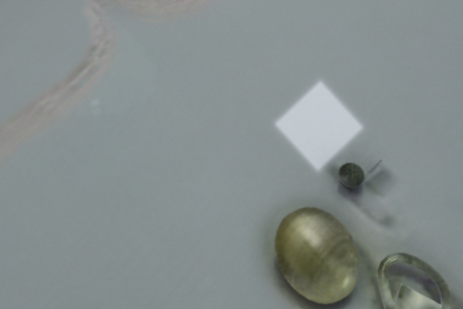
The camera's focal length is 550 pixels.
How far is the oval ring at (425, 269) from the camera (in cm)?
12.1
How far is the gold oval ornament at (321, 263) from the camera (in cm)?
12.5
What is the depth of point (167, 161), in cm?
15.6
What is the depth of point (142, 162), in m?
0.157
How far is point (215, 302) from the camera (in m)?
0.134
